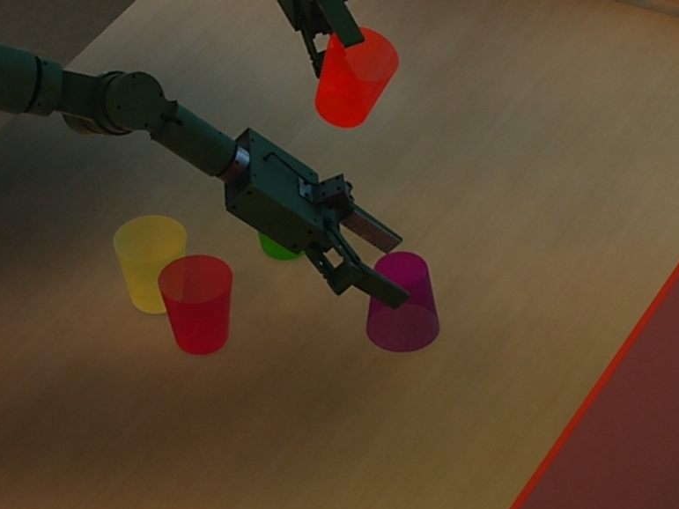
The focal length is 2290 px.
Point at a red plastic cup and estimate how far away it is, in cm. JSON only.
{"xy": [190, 313], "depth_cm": 234.0}
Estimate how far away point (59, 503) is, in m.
2.251
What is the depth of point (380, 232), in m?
2.359
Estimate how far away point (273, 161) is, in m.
2.258
